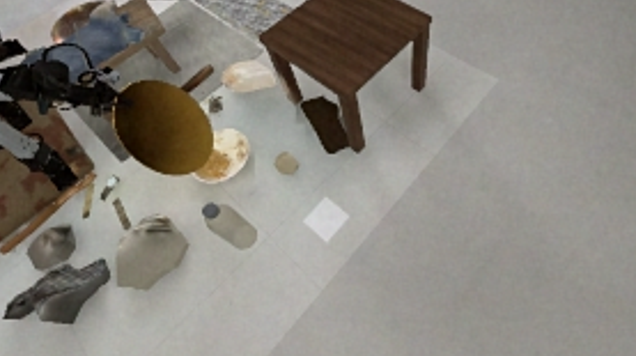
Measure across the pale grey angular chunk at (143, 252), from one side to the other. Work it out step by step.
Physical span ≈ 18.7 cm
Opposite edges: (127, 232), (162, 275)
Apparent span = √((162 - 127)² + (275 - 232)²) = 55 px
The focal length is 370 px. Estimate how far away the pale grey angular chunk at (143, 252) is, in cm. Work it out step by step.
Distance from the camera = focal length × physical span / apparent span = 370 × 18.7 / 55 = 125.8 cm
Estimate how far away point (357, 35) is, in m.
1.206
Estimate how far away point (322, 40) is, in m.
1.209
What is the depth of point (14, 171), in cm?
140.0
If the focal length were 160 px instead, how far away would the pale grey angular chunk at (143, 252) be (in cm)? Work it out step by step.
Distance from the camera = focal length × physical span / apparent span = 160 × 18.7 / 55 = 54.4 cm
